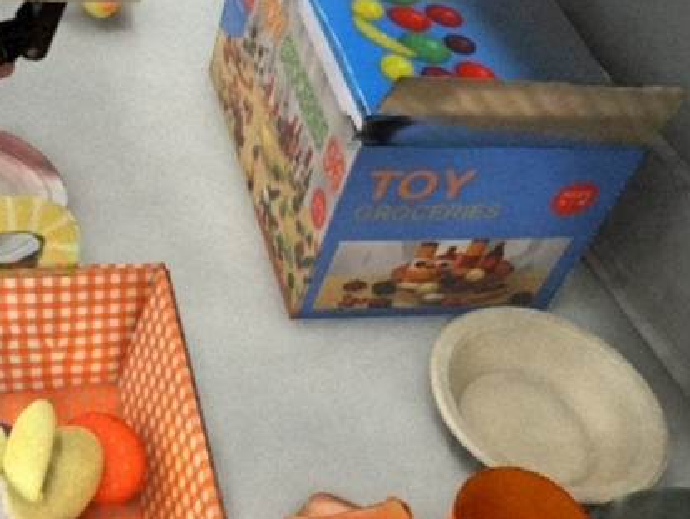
Prompt: From this vantage point, how far off is the blue play food box at (471, 117), in centimetres? Answer in JSON.
Response: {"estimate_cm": 64.6}

Prompt: From this vantage point, how far off is the beige bowl at (519, 385), in centimetres? Answer in JSON.
Response: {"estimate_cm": 76.0}

Prompt: From this vantage point, how far off is point (607, 2), in centimetres? Answer in JSON.
Response: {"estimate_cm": 86.5}

Prompt: From this vantage point, how far off is point (148, 170), in centimetres? Answer in JSON.
Response: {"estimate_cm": 81.4}

Prompt: From this vantage point, how far off is point (476, 494), in centimetres? Answer in JSON.
Response: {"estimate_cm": 61.0}

Prompt: From this vantage point, how far off is point (406, 243), in centimetres? Answer in JSON.
Response: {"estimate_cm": 71.5}

Prompt: Find the depth of point (574, 37). Report lengths in centimetres. Answer in JSON.
Response: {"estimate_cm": 77.3}

